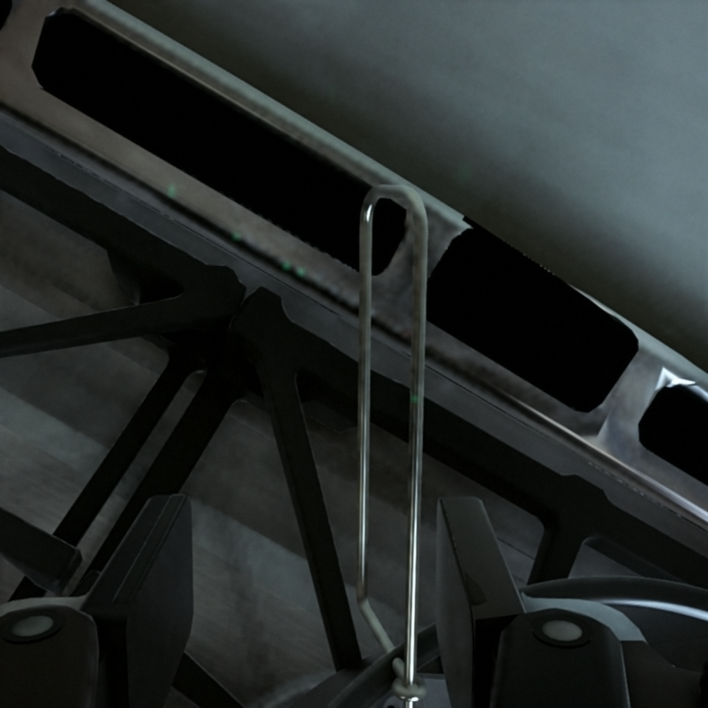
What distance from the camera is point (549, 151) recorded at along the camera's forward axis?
30.2cm

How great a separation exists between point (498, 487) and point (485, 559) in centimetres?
19.0

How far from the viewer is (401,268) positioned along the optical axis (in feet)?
0.94

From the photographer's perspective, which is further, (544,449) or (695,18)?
(544,449)

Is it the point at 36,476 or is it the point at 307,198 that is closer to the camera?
the point at 307,198

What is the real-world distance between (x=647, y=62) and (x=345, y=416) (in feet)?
0.49

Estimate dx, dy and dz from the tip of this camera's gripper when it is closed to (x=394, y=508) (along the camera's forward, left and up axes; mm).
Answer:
(211, -22, -31)

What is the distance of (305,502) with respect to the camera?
0.878 ft

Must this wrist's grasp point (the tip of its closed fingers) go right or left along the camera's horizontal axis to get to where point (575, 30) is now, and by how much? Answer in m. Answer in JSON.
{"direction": "right", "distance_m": 0.072}

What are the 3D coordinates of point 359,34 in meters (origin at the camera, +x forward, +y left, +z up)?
(0.297, -0.002, 0.112)

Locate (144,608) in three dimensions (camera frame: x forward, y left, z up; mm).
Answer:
(100, 25, -30)

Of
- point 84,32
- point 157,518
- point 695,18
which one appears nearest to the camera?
point 157,518

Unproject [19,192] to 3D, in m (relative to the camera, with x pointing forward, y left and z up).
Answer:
(0.283, 0.111, 0.054)

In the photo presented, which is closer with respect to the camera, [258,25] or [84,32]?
[84,32]

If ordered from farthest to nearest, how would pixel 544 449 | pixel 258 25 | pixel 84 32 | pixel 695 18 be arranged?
pixel 544 449
pixel 258 25
pixel 84 32
pixel 695 18

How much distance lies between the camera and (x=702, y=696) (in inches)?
3.17

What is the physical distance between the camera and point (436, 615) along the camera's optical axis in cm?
13.0

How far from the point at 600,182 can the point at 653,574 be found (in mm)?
138

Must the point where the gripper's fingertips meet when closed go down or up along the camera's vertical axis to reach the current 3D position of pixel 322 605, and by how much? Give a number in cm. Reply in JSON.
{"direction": "down", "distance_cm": 4.6}

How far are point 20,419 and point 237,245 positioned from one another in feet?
0.38

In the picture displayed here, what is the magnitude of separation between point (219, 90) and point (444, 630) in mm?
209

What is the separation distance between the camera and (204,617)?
1.052ft

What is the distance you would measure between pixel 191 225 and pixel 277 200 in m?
0.03

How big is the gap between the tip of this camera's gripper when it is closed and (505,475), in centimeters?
16.7

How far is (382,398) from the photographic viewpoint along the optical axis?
288 mm

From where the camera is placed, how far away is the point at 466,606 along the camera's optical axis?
0.319ft

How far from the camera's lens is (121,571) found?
10.2 cm
